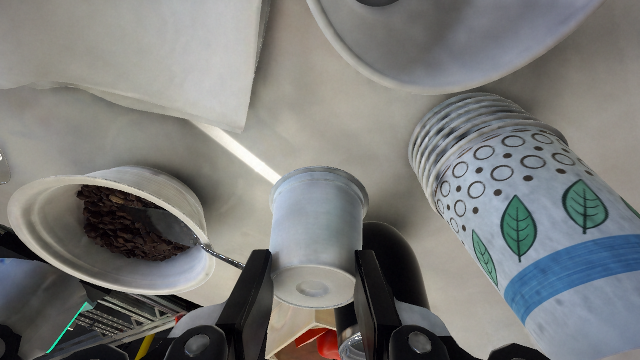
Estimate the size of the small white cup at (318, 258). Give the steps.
Physical size ≈ 6.2 cm
Endpoints: (318, 166), (318, 308)
Size in pixels = 308 − 166 = 142 px
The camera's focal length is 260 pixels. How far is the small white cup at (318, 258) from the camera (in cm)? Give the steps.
Distance = focal length × physical size ÷ size in pixels = 260 × 6.2 ÷ 142 = 11.4 cm
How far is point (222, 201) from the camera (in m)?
0.27
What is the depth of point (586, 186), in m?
0.12
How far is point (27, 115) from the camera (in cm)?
20.8
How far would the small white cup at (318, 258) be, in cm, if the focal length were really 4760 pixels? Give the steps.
Distance = focal length × physical size ÷ size in pixels = 4760 × 6.2 ÷ 142 = 207.8 cm
